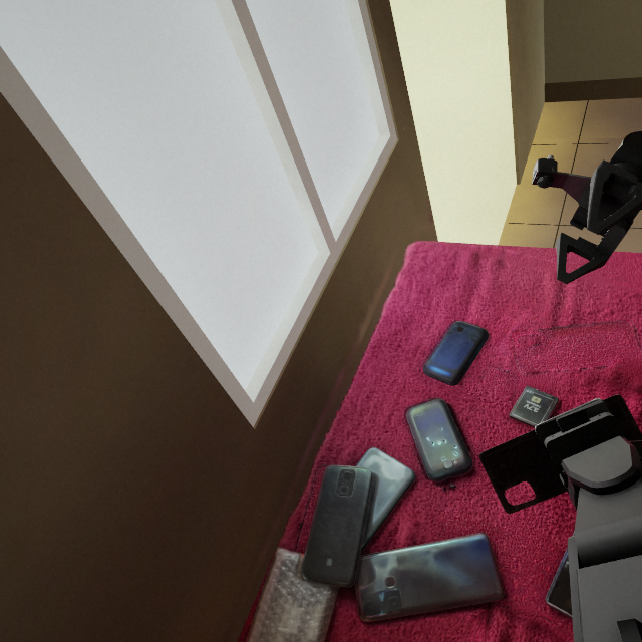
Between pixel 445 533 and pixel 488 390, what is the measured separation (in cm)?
21.2

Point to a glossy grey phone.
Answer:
(450, 584)

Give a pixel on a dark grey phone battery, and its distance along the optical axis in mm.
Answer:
[533,405], 790 mm

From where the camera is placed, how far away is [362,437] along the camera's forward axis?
0.842m

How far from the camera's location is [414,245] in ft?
3.501

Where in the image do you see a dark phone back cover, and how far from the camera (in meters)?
(544, 474), 0.631 meters

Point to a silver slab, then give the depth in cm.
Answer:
(390, 487), 77.5 cm

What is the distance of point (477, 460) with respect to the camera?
770 millimetres

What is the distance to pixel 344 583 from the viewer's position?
703 mm

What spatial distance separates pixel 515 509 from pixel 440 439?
167 mm

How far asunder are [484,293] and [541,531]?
388 millimetres

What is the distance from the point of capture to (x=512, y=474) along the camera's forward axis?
0.638 meters

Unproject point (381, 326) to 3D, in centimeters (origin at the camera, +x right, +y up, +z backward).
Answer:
(10.0, -0.9, -96.7)

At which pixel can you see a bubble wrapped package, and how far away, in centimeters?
[284, 602], 71.5 centimeters

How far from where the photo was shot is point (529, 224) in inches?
80.39

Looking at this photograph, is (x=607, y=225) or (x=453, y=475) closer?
(x=607, y=225)

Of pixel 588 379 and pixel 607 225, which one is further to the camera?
pixel 588 379

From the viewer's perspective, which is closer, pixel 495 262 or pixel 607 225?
pixel 607 225

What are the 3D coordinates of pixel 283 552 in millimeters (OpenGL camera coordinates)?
(-48, -298, -756)

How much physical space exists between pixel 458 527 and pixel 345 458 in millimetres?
182

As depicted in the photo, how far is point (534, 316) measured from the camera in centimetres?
88.8

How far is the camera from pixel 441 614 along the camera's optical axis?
0.667 metres
